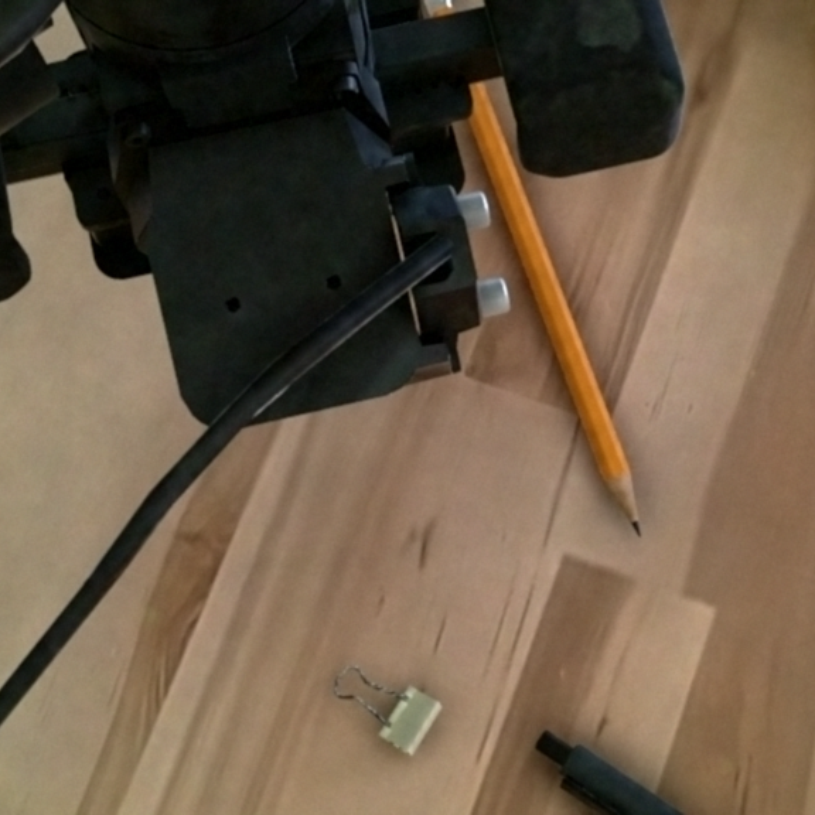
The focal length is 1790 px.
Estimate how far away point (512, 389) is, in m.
0.507
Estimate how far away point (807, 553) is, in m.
0.490
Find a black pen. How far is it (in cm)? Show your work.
Pixel: (592, 787)
Edges: (590, 808), (617, 768)
Apparent size = √((617 − 590)² + (808 − 768)²) = 48 px
True size ≈ 1.2 cm
Distance from the camera = focal length × true size ÷ apparent size = 1790 × 1.2 ÷ 48 = 44.8 cm
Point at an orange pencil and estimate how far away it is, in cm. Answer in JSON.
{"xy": [558, 326], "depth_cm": 50.4}
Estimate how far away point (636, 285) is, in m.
0.516
